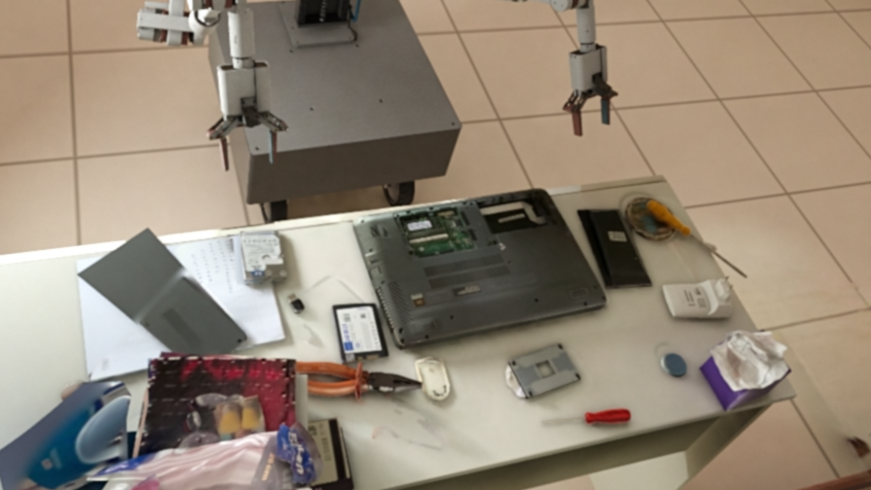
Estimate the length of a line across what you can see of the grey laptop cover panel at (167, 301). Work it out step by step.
True size ≈ 11.4 cm
Endpoints: (140, 326), (194, 277)
Size in the image = √((194 − 140)² + (326 − 277)²) = 73 px
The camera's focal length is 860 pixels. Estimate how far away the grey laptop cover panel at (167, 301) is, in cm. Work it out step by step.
Depth = focal length × true size ÷ size in the image = 860 × 11.4 ÷ 73 = 134.3 cm
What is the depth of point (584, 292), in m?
1.452
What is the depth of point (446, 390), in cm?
130.5
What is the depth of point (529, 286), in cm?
144.1
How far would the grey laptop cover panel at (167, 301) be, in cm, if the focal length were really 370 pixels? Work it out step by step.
Depth = focal length × true size ÷ size in the image = 370 × 11.4 ÷ 73 = 57.8 cm
